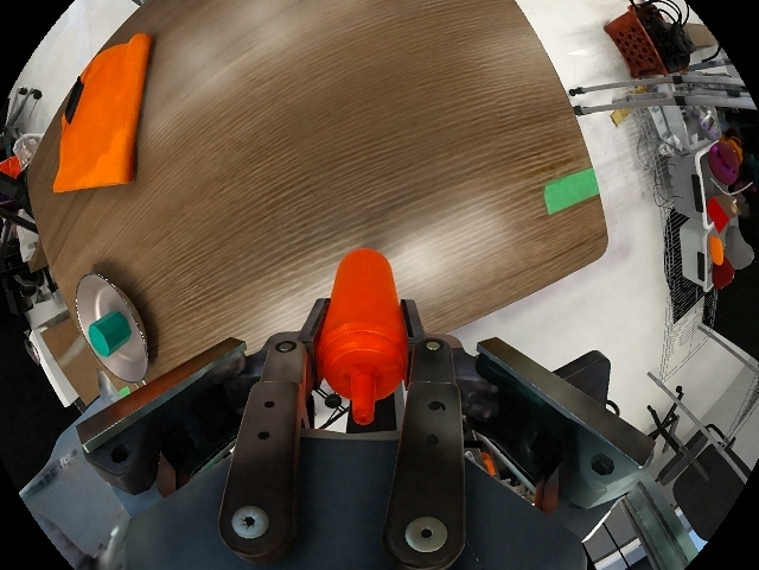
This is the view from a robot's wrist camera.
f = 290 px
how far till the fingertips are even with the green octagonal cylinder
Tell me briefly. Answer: Estimated 4.7 cm.
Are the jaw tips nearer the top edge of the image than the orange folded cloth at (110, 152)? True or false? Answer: False.
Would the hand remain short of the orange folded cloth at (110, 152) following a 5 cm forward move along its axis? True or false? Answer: True
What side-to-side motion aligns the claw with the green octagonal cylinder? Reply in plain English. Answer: Roughly 28.0 cm to the left for the green octagonal cylinder.
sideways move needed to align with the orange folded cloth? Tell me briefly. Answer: Probably 23.4 cm to the left.
